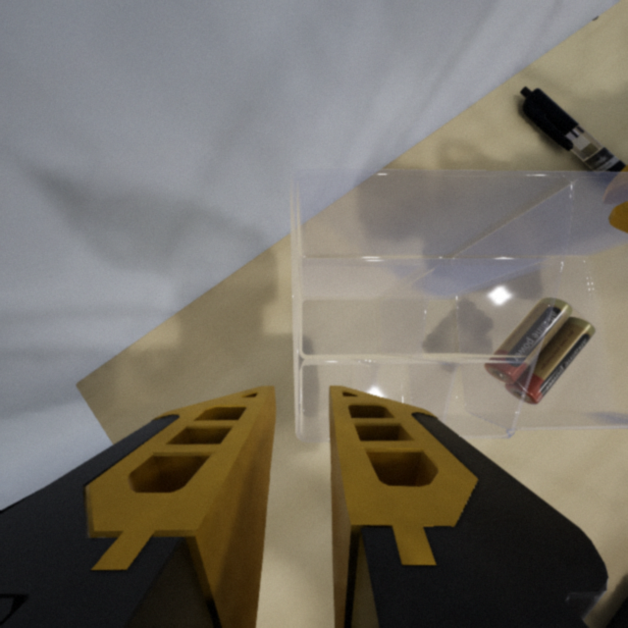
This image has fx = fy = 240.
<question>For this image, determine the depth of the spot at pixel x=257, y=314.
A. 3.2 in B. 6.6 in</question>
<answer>B. 6.6 in</answer>
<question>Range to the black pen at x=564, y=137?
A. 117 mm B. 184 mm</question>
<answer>B. 184 mm</answer>
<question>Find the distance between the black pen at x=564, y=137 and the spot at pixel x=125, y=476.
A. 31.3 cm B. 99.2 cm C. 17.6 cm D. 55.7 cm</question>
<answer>A. 31.3 cm</answer>
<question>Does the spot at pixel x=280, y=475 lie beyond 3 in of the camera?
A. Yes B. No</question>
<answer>A. Yes</answer>
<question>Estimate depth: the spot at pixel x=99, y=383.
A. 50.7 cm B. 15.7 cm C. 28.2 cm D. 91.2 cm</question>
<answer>B. 15.7 cm</answer>
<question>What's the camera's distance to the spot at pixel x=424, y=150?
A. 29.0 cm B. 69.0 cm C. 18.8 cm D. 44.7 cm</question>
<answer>C. 18.8 cm</answer>
